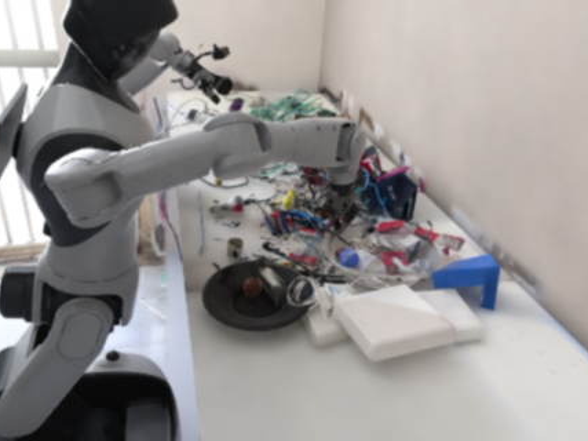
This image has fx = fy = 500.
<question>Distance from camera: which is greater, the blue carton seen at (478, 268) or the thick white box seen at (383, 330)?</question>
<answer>blue carton</answer>
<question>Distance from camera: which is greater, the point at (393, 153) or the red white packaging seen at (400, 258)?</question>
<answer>point at (393, 153)</answer>
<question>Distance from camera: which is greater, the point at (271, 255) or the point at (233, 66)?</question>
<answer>point at (233, 66)</answer>
